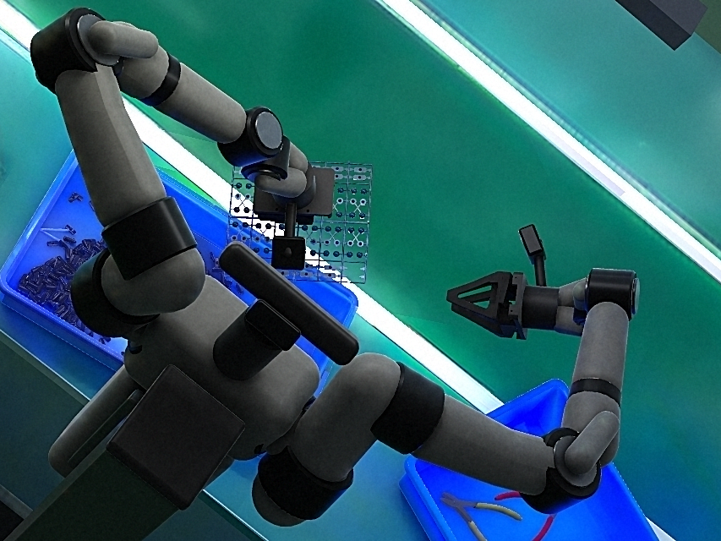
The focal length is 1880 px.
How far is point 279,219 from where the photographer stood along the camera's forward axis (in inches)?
95.64

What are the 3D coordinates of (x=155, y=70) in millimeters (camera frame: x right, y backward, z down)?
(-232, -2124, -225)

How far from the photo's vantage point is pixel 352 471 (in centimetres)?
216.8

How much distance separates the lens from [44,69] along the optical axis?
2038 millimetres

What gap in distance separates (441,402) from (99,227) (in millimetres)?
721

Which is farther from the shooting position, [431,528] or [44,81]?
[431,528]

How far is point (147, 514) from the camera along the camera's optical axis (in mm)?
2056

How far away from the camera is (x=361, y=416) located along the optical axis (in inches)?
81.34

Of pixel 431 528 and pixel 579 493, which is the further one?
pixel 431 528

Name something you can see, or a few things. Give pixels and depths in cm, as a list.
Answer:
- yellow handled cutters (449, 498): 267.3 cm
- dark plastic parts runner (336, 253): 249.5 cm
- blue plastic tray (31, 243): 255.0 cm

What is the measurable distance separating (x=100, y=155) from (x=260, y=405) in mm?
331

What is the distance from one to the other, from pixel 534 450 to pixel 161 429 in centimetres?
43.3

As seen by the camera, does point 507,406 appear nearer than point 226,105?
No

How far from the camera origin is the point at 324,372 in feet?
8.562

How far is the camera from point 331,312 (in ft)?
8.912

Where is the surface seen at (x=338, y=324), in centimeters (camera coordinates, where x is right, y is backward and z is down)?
(-2.4, -201.6, 5.7)

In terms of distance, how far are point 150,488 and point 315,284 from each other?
72.6cm

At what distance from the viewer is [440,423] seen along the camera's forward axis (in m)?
2.088
